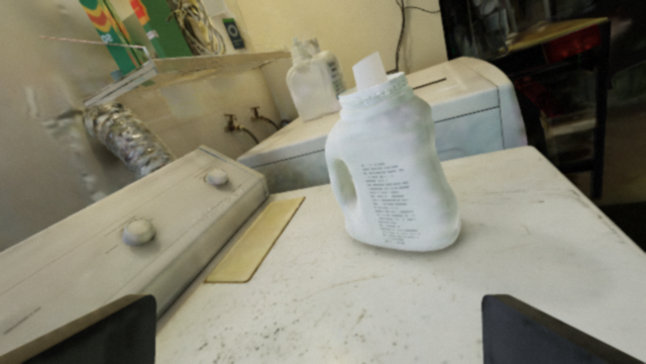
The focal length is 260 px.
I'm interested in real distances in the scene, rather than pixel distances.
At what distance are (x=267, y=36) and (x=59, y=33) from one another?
2.819 feet

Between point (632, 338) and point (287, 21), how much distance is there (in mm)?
1452

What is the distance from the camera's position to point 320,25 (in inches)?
48.01

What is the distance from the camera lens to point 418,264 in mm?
281

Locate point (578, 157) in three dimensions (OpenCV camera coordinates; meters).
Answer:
(1.371, -0.132, 1.374)

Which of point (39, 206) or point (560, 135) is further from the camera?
point (560, 135)

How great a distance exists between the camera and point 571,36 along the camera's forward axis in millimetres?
1133

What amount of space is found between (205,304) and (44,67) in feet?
2.318

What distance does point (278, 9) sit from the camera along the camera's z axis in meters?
1.242

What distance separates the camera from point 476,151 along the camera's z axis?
1.722 ft

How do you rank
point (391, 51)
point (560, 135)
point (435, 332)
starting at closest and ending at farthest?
point (435, 332) < point (391, 51) < point (560, 135)

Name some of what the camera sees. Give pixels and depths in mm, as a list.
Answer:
- white detergent bottle (391, 137): 236 mm
- large white jug (317, 95): 854 mm
- yellowish rectangular panel (242, 253): 427 mm

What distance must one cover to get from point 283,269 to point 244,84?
1127mm

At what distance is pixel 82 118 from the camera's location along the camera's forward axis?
645mm

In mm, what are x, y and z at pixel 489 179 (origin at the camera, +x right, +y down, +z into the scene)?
(236, -4, 365)

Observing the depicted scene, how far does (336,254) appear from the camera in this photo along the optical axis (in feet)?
1.133

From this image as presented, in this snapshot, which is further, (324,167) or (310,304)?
(324,167)

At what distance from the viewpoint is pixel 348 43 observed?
121.9 centimetres
